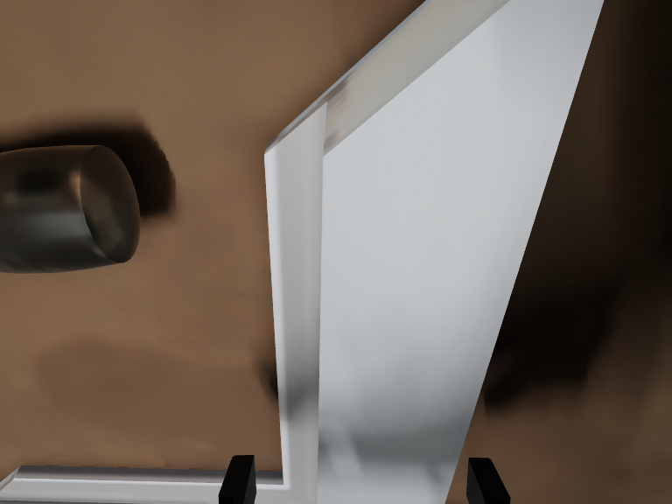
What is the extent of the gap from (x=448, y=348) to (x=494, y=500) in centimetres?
6.0

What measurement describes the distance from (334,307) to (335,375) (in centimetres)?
2.4

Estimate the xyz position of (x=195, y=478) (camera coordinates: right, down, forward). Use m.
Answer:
(-0.061, 0.099, 0.225)

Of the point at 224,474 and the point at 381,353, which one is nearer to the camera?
the point at 381,353

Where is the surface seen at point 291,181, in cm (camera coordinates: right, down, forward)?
(-1.1, -1.8, 13.2)

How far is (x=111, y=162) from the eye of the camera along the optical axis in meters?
0.124

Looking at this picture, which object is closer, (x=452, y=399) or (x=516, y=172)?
(x=516, y=172)

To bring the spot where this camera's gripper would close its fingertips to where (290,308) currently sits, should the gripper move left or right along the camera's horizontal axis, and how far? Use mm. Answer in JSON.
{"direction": "left", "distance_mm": 23}

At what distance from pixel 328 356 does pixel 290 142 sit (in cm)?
5.4

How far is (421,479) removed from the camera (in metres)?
0.163

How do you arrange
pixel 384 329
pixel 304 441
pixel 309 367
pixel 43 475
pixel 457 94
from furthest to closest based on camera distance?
pixel 43 475
pixel 304 441
pixel 309 367
pixel 384 329
pixel 457 94

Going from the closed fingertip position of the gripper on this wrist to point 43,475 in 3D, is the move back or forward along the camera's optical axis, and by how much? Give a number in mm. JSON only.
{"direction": "forward", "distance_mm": 51}

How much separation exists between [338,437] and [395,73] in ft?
0.338

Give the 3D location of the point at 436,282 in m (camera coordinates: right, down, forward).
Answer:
(0.022, 0.007, 0.113)

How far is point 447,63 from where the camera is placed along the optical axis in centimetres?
8.5

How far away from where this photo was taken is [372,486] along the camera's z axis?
16.6 centimetres

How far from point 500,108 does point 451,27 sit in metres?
0.017

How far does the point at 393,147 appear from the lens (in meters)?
0.094

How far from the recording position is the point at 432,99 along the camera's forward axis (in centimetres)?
8.9

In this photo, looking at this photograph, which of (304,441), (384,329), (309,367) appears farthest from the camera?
(304,441)

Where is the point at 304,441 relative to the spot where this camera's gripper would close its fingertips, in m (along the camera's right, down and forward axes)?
(-0.021, -0.002, 0.028)

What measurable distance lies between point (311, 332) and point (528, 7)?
0.112 m

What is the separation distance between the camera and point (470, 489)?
0.170 meters

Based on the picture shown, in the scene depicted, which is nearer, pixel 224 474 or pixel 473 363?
pixel 473 363

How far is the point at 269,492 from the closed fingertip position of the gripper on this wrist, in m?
0.072

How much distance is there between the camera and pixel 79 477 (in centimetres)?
22.4

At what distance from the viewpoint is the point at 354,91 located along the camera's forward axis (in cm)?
10.7
